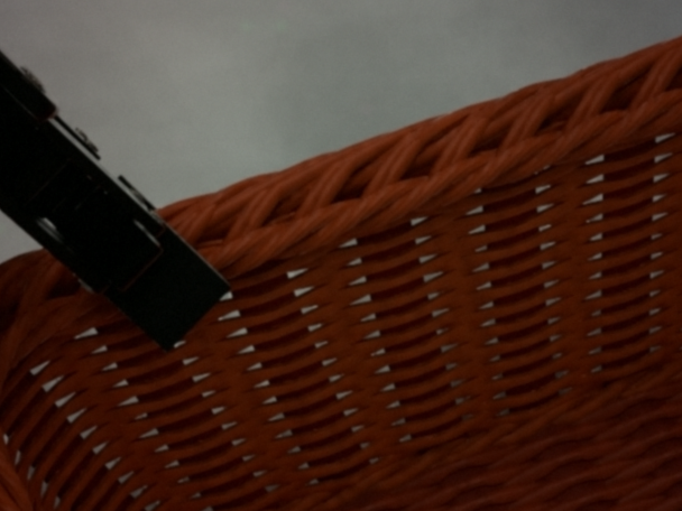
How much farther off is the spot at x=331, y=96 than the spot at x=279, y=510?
0.087 metres
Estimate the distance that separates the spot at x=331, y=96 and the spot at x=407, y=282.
0.121 metres
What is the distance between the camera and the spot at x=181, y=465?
0.531 metres
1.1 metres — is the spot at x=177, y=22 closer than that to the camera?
yes
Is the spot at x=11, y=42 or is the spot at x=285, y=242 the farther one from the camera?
the spot at x=11, y=42
